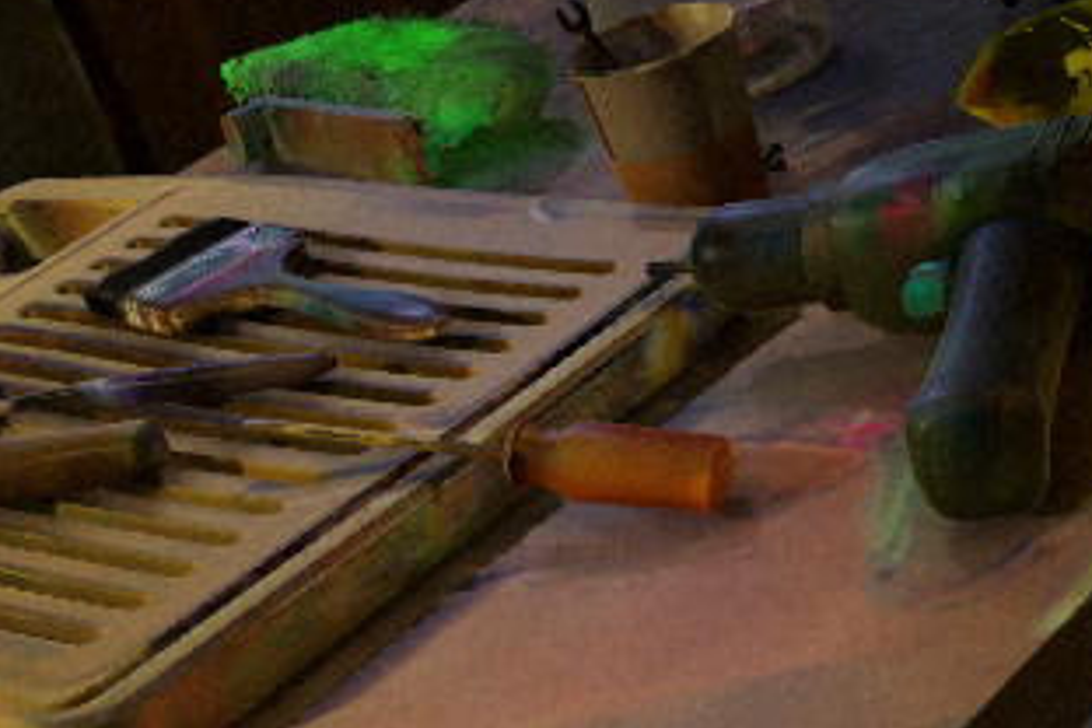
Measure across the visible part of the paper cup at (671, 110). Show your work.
Real size ≈ 6.4 cm
Opposite edges: (595, 124), (748, 97)
Size in the image = √((748 - 595)² + (124 - 97)²) = 155 px
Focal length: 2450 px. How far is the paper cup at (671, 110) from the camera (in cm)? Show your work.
Distance = focal length · real size / size in the image = 2450 · 6.4 / 155 = 101.2 cm
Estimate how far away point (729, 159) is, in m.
1.009
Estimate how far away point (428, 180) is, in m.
1.195
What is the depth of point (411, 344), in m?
0.941
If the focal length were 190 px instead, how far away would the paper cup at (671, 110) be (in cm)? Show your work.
Distance = focal length · real size / size in the image = 190 · 6.4 / 155 = 7.8 cm
